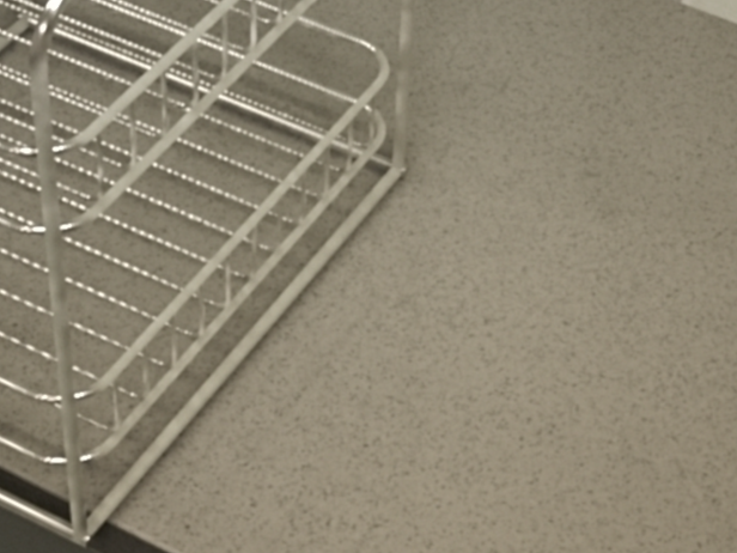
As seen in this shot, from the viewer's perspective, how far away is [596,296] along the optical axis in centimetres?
131.2

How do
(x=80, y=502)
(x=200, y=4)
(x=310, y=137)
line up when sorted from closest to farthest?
(x=80, y=502), (x=310, y=137), (x=200, y=4)

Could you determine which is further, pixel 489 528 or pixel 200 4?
pixel 200 4

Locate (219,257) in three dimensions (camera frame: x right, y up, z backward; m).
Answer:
(-0.083, 0.010, -1.178)

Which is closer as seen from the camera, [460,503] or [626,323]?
[460,503]

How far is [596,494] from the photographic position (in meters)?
1.197

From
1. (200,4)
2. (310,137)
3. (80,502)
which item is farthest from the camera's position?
(200,4)

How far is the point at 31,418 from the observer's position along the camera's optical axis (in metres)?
1.224

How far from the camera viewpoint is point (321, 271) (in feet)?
4.331

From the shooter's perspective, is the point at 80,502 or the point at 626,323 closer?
the point at 80,502

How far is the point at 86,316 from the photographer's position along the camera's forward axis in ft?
4.214

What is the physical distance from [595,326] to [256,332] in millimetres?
209

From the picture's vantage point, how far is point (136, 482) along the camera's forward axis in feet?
3.910

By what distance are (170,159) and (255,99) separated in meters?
0.084

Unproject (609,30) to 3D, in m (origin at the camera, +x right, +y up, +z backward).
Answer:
(0.174, 0.178, -1.509)

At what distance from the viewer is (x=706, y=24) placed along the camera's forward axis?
1.518 metres

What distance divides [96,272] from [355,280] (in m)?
0.162

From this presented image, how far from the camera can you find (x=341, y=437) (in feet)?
4.007

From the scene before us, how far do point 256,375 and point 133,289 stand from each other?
106mm

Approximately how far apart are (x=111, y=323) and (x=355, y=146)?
219 mm

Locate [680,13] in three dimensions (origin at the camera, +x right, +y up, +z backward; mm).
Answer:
(228, 192, -1526)

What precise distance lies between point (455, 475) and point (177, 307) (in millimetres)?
190

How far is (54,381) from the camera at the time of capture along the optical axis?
1245 mm
